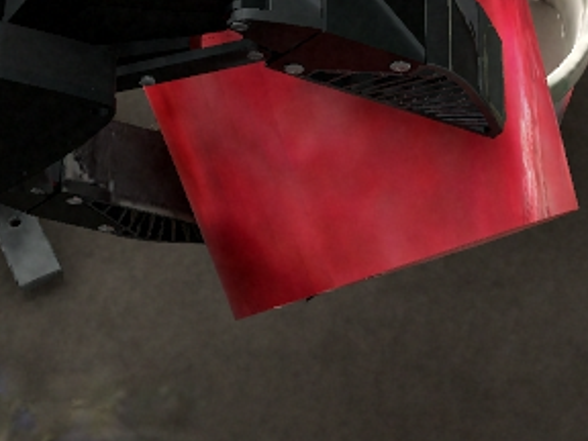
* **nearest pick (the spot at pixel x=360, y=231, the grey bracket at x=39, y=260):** the spot at pixel x=360, y=231
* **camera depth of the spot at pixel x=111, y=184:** 19 inches
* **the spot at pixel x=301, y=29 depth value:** 14 inches
